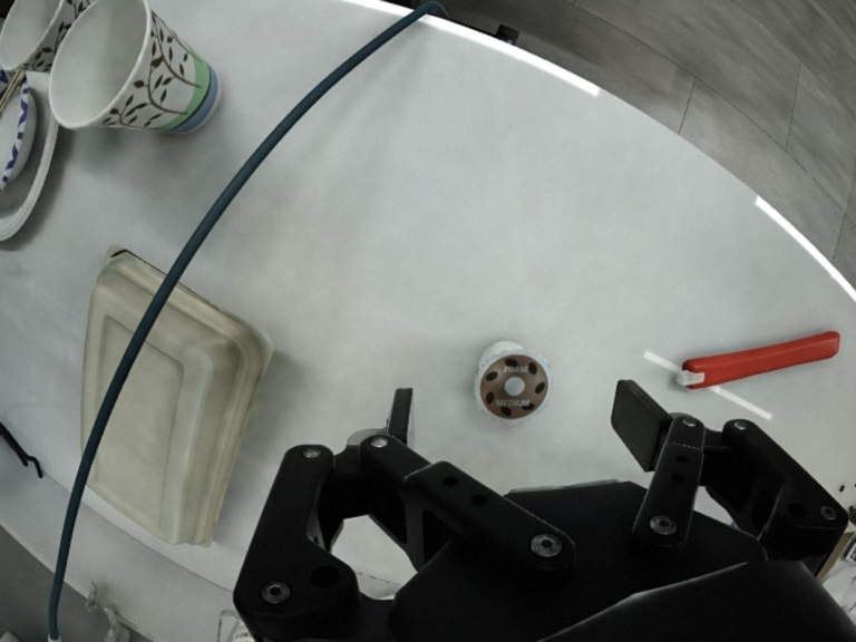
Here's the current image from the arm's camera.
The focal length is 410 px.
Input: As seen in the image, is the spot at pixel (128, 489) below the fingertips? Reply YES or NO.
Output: YES
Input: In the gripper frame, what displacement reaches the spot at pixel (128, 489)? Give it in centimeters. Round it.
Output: 28 centimeters to the left, then 13 centimeters down, then 6 centimeters forward
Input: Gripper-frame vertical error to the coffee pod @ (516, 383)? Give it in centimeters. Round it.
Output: 3 centimeters down
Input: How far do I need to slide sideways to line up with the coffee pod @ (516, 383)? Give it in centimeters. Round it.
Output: 2 centimeters to the right
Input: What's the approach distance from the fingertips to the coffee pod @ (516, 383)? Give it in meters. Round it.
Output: ~0.08 meters
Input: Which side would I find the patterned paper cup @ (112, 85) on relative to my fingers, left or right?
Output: Left
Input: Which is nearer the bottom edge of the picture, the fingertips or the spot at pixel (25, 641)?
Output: The spot at pixel (25, 641)
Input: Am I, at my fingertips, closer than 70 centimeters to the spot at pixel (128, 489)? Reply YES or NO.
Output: YES
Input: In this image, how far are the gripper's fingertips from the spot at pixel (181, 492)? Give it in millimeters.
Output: ~251 millimeters
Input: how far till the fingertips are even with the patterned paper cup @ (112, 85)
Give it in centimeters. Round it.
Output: ~8 centimeters
